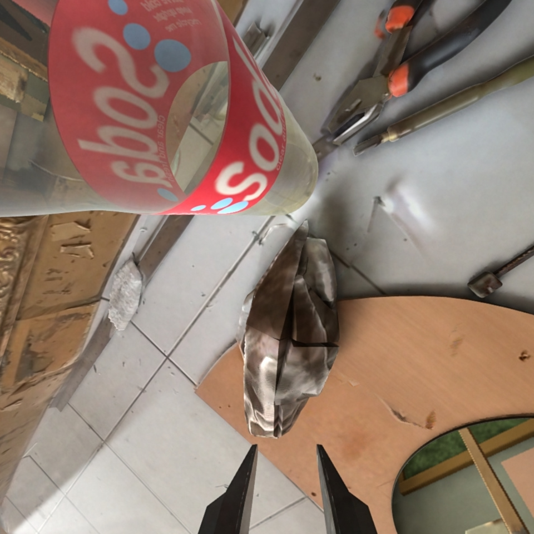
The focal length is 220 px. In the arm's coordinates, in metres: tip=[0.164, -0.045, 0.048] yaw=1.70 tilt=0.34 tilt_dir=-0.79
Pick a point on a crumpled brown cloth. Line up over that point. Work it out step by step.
Crumpled brown cloth: at (287, 294)
Spot straight below the gripper: (318, 333)
Gap right in the image ≈ -0.031 m
Gap up in the image ≈ 0.037 m
Image right, in the arm's axes = (cos(yaw), sin(yaw)) = (cos(1.70), sin(1.70)) = (-0.129, 0.992)
Image up, in the arm's axes = (-sin(yaw), cos(yaw)) = (-0.992, -0.129)
Move = gap right · image right + gap up · image up = -0.031 · (-0.129, 0.992) + 0.037 · (-0.992, -0.129) = (-0.033, -0.036) m
Goal = tip + move = (0.164, -0.045) + (-0.033, -0.036) = (0.131, -0.081) m
Length of the move = √((-0.033)² + (-0.036)²) = 0.049 m
Lined up before moving (within 0.02 m)? 0.049 ≥ 0.02, so no
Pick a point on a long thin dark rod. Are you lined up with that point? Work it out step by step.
Long thin dark rod: at (486, 284)
Spot straight below the gripper: (318, 333)
Gap right in the image ≈ 0.153 m
Gap up in the image ≈ 0.050 m
Image right, in the arm's axes = (cos(yaw), sin(yaw)) = (cos(1.70), sin(1.70)) = (-0.129, 0.992)
Image up, in the arm's axes = (-sin(yaw), cos(yaw)) = (-0.992, -0.129)
Move = gap right · image right + gap up · image up = 0.153 · (-0.129, 0.992) + 0.050 · (-0.992, -0.129) = (-0.069, 0.145) m
Goal = tip + move = (0.164, -0.045) + (-0.069, 0.145) = (0.095, 0.100) m
Length of the move = √((-0.069)² + 0.145²) = 0.161 m
Lined up (within 0.02 m)? 0.161 ≥ 0.02, so no
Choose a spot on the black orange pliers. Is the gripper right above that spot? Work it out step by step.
Black orange pliers: at (484, 15)
Spot straight below the gripper: (318, 333)
Gap right in the image ≈ 0.114 m
Gap up in the image ≈ 0.264 m
Image right, in the arm's axes = (cos(yaw), sin(yaw)) = (cos(1.70), sin(1.70)) = (-0.129, 0.992)
Image up, in the arm's axes = (-sin(yaw), cos(yaw)) = (-0.992, -0.129)
Move = gap right · image right + gap up · image up = 0.114 · (-0.129, 0.992) + 0.264 · (-0.992, -0.129) = (-0.277, 0.079) m
Goal = tip + move = (0.164, -0.045) + (-0.277, 0.079) = (-0.113, 0.034) m
Length of the move = √((-0.277)² + 0.079²) = 0.288 m
Lined up (within 0.02 m)? 0.288 ≥ 0.02, so no
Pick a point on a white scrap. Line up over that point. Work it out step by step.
White scrap: at (128, 301)
Spot straight below the gripper: (318, 333)
Gap right in the image ≈ -0.304 m
Gap up in the image ≈ -0.015 m, ignoring height (the point only appears above the landing spot because of the viewpoint)
Image right, in the arm's axes = (cos(yaw), sin(yaw)) = (cos(1.70), sin(1.70)) = (-0.129, 0.992)
Image up, in the arm's axes = (-sin(yaw), cos(yaw)) = (-0.992, -0.129)
Move = gap right · image right + gap up · image up = -0.304 · (-0.129, 0.992) + (-0.015) · (-0.992, -0.129) = (0.054, -0.300) m
Goal = tip + move = (0.164, -0.045) + (0.054, -0.300) = (0.218, -0.345) m
Length of the move = √(0.054² + (-0.300)²) = 0.305 m
Lined up before moving (within 0.02 m)? 0.305 ≥ 0.02, so no
